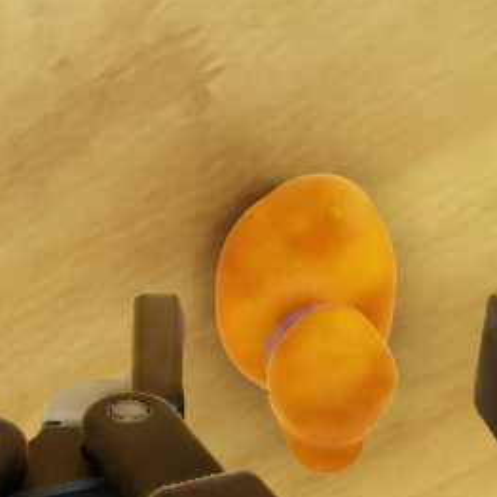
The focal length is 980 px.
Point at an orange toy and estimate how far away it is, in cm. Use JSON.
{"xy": [279, 262], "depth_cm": 19.3}
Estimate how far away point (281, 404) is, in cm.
17.9
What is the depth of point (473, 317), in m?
0.222
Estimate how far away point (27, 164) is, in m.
0.210
